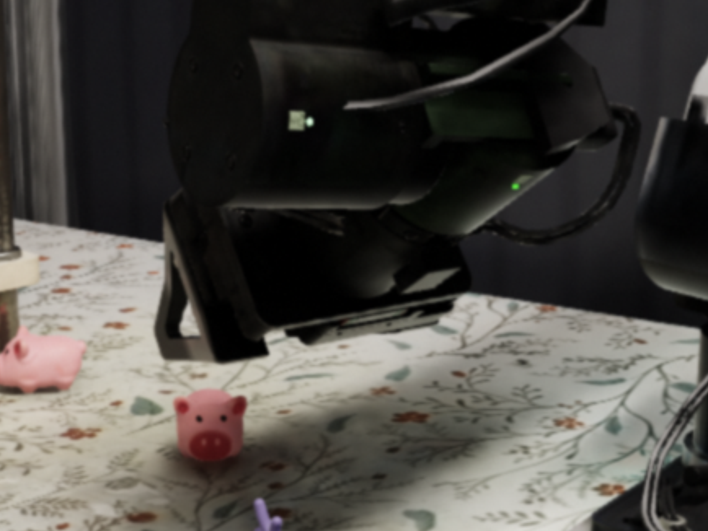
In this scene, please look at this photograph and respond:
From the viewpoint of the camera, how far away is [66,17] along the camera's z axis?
127.1 centimetres

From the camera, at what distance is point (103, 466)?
0.673 m

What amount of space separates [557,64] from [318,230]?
0.103 meters

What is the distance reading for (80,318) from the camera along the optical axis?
0.938 metres

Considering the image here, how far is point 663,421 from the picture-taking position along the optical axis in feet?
2.450

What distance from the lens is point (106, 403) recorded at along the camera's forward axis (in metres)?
0.767

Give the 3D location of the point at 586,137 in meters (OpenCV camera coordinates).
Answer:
(0.077, -0.042, 0.492)

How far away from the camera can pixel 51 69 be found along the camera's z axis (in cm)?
126.3

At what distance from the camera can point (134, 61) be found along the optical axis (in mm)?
1229

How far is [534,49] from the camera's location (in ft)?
1.447

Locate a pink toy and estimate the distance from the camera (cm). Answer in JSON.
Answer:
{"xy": [26, 360], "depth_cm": 77.1}

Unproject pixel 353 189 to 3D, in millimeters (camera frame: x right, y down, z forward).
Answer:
(0, -23, 451)
